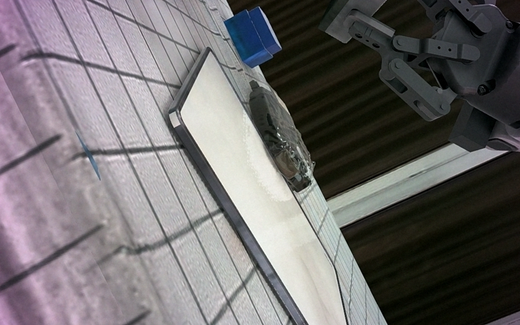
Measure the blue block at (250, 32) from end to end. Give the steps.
Real size ≈ 8.4 cm
Endpoints: (240, 12), (265, 61)
Size in pixels = √((265 − 240)² + (61 − 12)²) = 55 px
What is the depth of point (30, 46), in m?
0.228
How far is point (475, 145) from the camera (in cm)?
49.3
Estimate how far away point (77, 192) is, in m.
0.228
